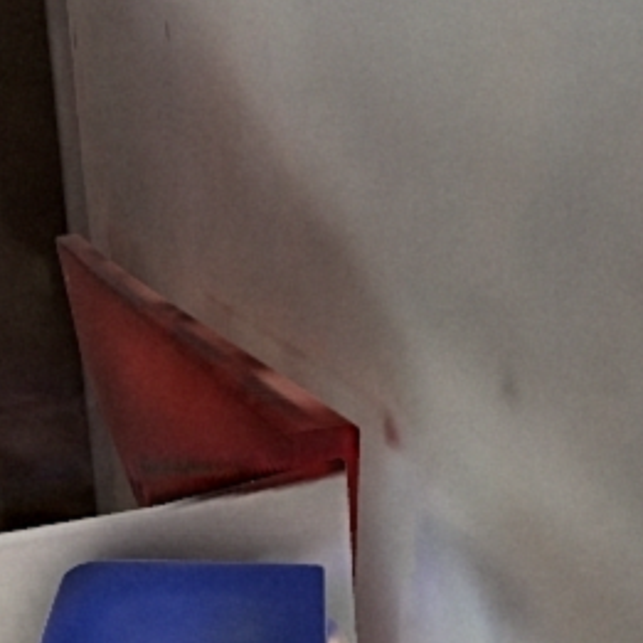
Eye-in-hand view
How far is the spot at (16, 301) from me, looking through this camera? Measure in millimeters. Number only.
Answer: 881
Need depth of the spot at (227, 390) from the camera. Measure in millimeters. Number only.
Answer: 236
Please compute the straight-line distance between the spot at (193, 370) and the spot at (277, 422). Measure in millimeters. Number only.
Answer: 68
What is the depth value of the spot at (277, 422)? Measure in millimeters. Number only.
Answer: 205
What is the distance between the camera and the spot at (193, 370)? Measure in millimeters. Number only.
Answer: 266
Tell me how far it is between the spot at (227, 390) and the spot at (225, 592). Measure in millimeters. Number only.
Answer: 87
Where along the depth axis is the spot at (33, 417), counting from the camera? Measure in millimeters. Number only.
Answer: 910
